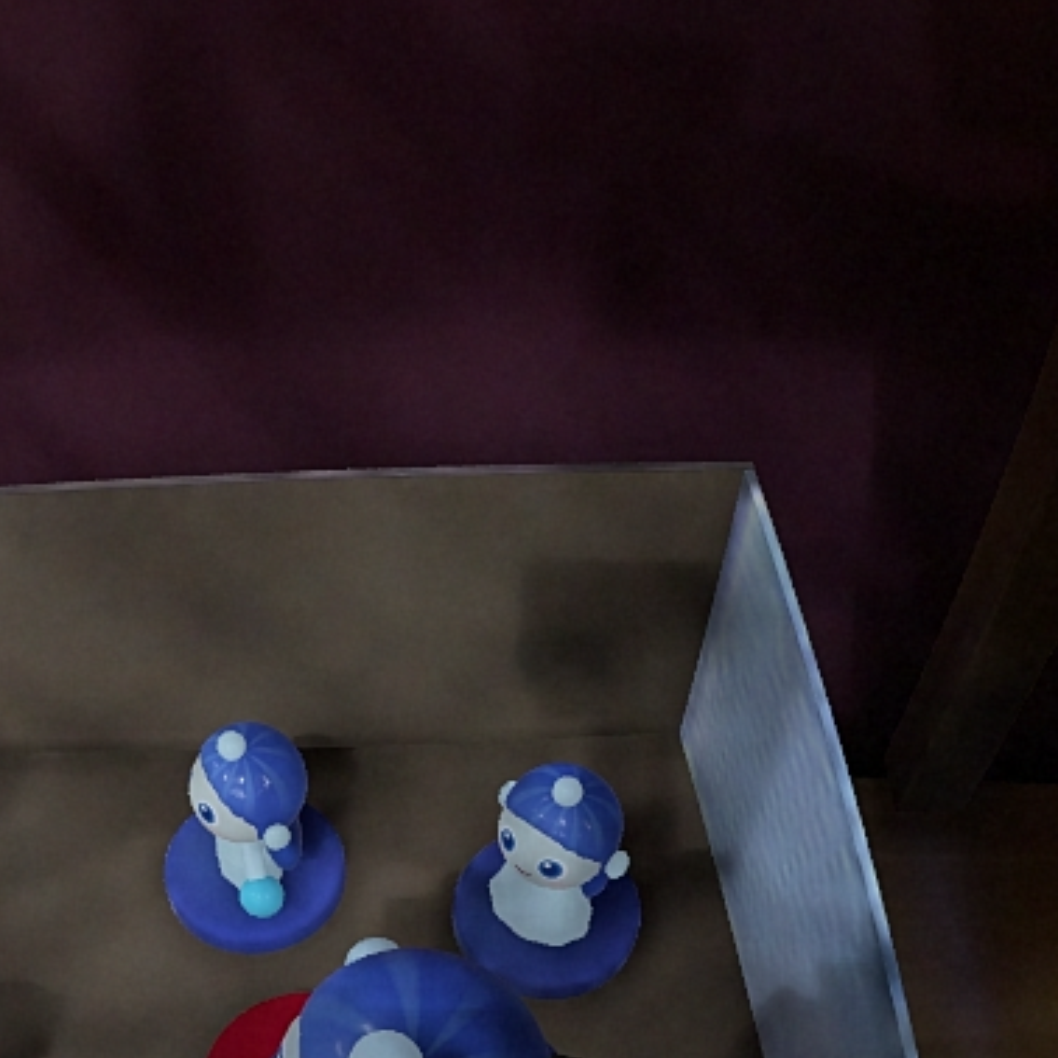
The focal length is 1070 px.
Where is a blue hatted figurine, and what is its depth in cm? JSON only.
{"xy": [247, 787], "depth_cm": 22.1}
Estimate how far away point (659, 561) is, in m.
0.251
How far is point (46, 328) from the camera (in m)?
0.283
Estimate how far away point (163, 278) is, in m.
0.260
